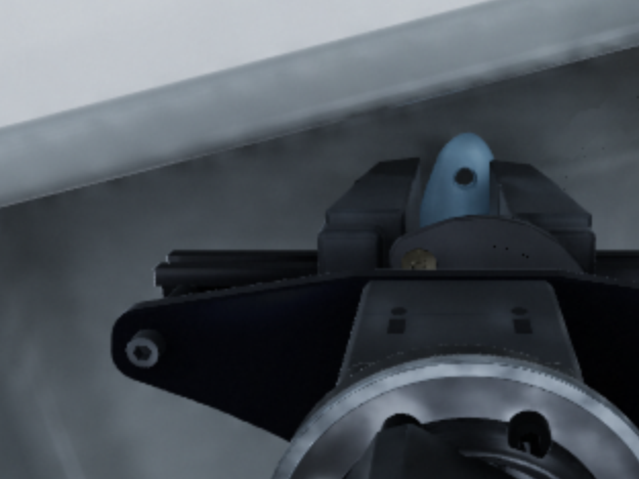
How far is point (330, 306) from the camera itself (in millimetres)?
122

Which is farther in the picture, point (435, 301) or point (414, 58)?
point (414, 58)

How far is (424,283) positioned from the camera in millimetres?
116

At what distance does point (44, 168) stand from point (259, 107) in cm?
3.9

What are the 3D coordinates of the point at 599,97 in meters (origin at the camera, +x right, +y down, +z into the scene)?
(0.068, -0.035, 0.187)

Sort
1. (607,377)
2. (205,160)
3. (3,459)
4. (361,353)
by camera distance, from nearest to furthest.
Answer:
(361,353)
(607,377)
(205,160)
(3,459)

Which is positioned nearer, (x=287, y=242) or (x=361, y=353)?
(x=361, y=353)

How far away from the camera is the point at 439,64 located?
0.425 feet

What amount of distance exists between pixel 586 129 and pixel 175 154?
10.3cm

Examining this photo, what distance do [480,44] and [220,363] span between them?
65mm

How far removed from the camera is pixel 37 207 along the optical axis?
22.0cm

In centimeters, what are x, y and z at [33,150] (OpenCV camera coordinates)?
(-4.8, -1.6, 14.6)

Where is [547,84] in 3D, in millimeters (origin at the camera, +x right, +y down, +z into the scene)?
(56, -38, 189)

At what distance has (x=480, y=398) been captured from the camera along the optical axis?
0.244 ft

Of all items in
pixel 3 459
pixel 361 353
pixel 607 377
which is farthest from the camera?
pixel 3 459

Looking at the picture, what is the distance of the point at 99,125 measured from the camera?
14.3 cm

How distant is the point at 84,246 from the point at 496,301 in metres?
0.141

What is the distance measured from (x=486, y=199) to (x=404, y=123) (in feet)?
0.110

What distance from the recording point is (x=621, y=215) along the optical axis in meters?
0.196

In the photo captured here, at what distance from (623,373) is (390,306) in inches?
1.53

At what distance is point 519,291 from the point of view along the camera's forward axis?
4.39 inches

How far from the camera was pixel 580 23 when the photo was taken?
0.124 metres

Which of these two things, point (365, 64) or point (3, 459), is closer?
point (365, 64)
